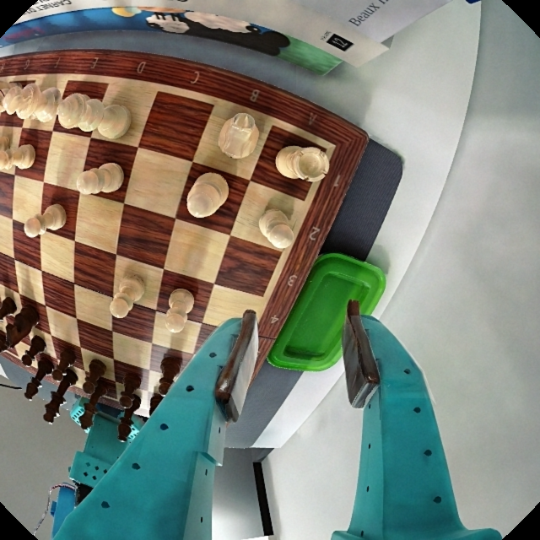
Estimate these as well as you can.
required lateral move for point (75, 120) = left
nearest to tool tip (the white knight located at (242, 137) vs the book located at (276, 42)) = the white knight
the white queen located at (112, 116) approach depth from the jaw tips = 6 cm
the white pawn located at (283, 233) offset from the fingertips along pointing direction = 4 cm
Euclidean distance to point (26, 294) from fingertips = 20 cm
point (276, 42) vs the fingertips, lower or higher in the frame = higher
